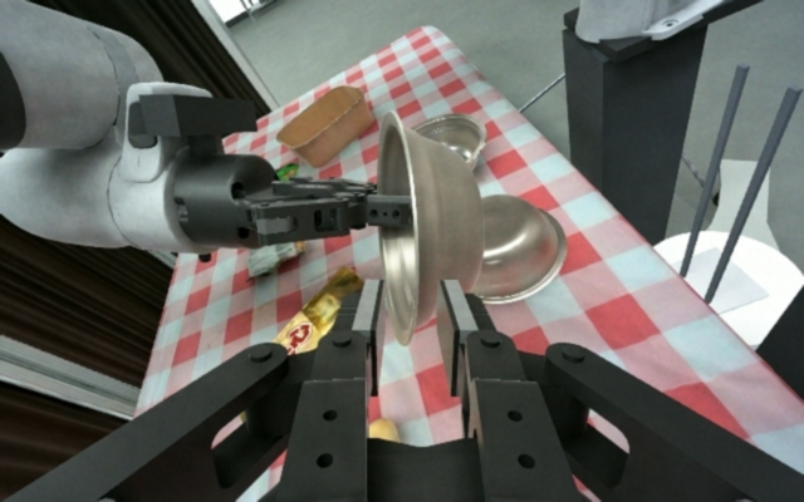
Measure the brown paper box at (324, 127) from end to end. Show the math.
Physical size ≈ 15.4 cm
Endpoints: (294, 154), (364, 94)
Size in pixels = √((364 - 294)² + (154 - 94)²) = 92 px
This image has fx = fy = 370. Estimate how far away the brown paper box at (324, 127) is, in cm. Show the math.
Depth = focal length · physical size / size in pixels = 370 · 15.4 / 92 = 61.9 cm
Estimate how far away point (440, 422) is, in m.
0.314
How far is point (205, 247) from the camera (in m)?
0.306
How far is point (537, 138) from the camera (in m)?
0.483
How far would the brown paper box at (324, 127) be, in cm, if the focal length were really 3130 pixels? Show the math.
Depth = focal length · physical size / size in pixels = 3130 · 15.4 / 92 = 523.9 cm
